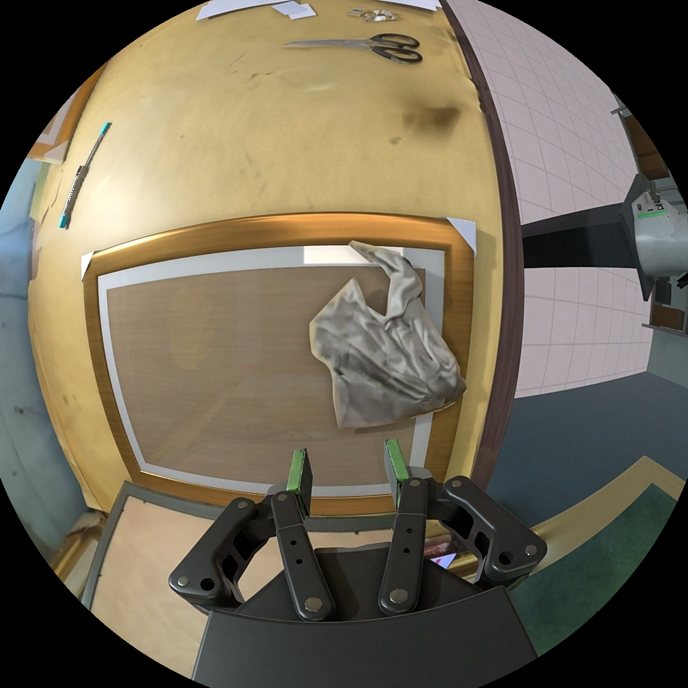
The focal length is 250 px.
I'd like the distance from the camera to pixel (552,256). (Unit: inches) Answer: 21 in
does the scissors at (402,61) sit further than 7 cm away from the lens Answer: yes
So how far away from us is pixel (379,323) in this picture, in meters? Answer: 0.22 m
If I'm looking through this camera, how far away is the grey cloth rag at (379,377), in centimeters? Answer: 23 cm
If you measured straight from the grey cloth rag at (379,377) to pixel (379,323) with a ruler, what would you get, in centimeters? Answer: 5 cm
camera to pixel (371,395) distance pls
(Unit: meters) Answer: 0.23 m
